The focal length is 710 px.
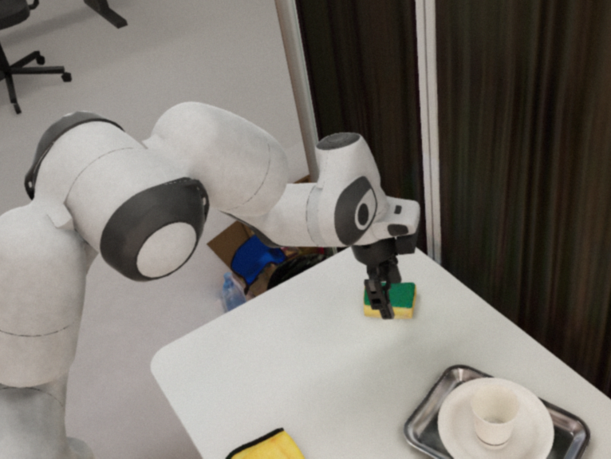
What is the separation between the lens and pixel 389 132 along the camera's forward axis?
1614mm

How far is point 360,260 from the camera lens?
1.181m

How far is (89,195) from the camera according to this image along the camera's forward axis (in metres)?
0.692

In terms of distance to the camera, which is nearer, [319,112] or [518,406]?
[518,406]

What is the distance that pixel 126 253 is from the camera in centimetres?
67.1

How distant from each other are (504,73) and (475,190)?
28.0 cm

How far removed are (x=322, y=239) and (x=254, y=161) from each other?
10.66 inches

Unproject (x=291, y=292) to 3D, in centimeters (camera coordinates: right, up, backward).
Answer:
(-2.9, -13.0, -147.1)

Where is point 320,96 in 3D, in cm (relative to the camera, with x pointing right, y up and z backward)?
(4.2, 38.0, -205.0)

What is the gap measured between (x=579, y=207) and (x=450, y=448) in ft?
1.495

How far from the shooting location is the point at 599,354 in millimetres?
1357

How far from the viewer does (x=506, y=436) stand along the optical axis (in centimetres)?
110.2

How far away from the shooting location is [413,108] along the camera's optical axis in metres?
1.442

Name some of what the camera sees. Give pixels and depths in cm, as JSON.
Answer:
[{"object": "white paper cup", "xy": [483, 409], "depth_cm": 114.6}]

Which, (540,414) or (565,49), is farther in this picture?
(540,414)

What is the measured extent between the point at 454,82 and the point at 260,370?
0.637m

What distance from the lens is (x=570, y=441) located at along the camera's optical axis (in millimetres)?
1127

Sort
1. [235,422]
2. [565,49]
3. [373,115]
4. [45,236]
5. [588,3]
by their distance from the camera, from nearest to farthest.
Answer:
1. [45,236]
2. [588,3]
3. [565,49]
4. [235,422]
5. [373,115]
